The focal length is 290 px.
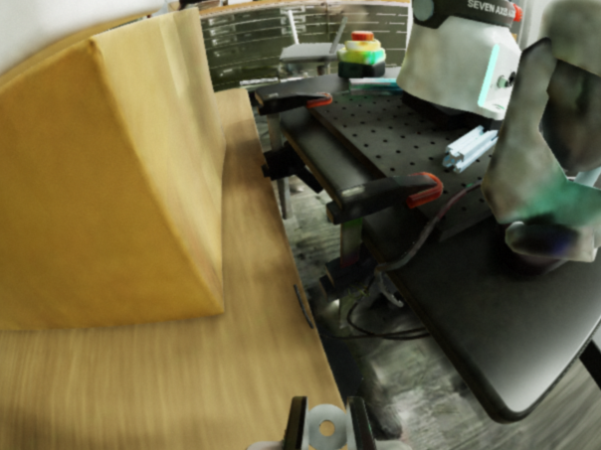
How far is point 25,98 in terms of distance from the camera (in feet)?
0.332

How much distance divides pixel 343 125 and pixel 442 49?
5.93 inches

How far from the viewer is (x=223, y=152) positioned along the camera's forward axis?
485 millimetres

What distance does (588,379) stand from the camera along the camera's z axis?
1.951 ft

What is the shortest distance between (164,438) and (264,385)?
0.354 ft

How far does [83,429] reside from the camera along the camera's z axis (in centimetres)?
18.2

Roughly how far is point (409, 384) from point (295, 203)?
98.8 centimetres

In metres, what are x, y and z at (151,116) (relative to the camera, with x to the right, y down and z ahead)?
(-0.105, -0.073, 0.174)

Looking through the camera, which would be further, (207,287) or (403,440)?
(403,440)

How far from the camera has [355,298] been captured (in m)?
0.246

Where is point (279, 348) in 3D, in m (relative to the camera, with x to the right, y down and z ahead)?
(-0.021, 0.113, 0.250)

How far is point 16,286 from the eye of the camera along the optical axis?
192 mm

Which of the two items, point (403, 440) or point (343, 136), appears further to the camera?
point (403, 440)

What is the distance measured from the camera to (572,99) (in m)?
0.085

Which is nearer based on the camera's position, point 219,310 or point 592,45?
point 592,45

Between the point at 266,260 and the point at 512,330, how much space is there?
25.3cm

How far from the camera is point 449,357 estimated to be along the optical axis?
161 mm
